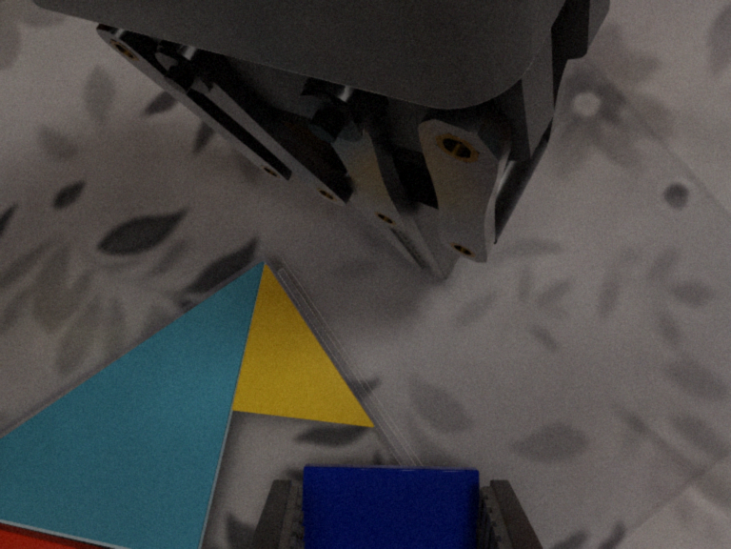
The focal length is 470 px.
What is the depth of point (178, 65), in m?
0.082
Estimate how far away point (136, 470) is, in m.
0.155
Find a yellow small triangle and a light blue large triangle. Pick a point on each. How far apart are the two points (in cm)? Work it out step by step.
Yellow small triangle: at (282, 388), depth ≈ 15.9 cm
Light blue large triangle: at (84, 453), depth ≈ 15.6 cm
Offset in the image plane ≈ 6.8 cm
Depth offset = 15.9 − 15.6 = 0.3 cm
Distance = √(offset in the image plane² + depth offset²) = √(6.8² + 0.3²) = 6.8 cm
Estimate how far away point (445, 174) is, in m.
0.068
